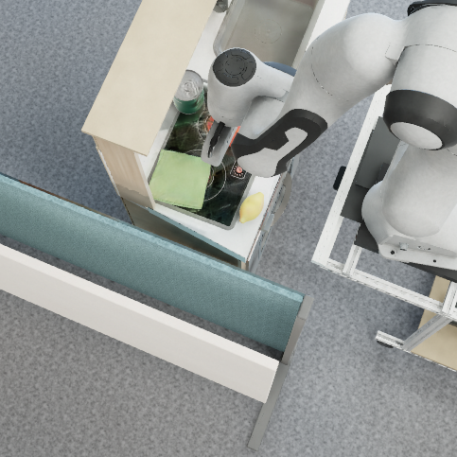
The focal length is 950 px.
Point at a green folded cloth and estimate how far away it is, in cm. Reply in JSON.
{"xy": [173, 179], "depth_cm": 188.5}
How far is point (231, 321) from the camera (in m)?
2.262
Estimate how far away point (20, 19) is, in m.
2.783
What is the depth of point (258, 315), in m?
2.010
